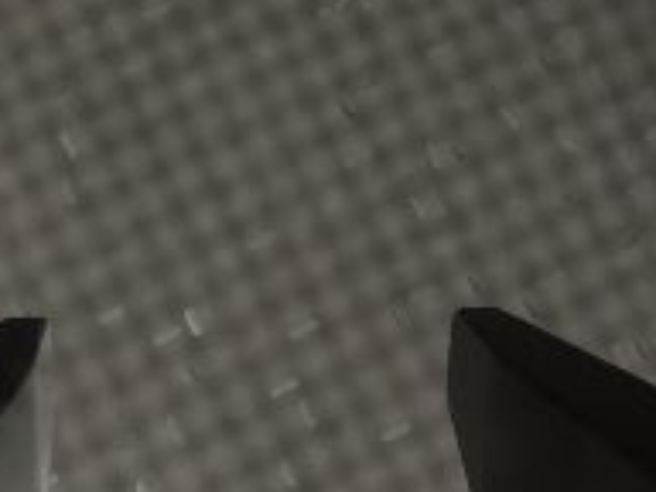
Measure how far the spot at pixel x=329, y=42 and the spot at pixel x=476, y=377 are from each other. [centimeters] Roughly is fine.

14cm

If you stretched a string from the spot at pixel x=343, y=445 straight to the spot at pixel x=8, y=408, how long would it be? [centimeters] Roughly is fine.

15cm

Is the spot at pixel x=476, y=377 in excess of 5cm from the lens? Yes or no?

yes

